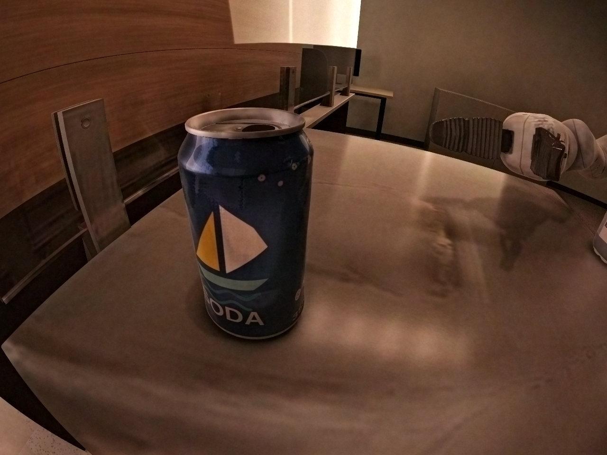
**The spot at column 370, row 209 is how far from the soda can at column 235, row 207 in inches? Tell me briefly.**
I get 8.6 in.

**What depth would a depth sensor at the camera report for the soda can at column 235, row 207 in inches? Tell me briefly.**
About 4.3 in from the camera.

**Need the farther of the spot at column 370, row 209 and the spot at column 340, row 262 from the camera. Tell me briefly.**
Farther: the spot at column 370, row 209

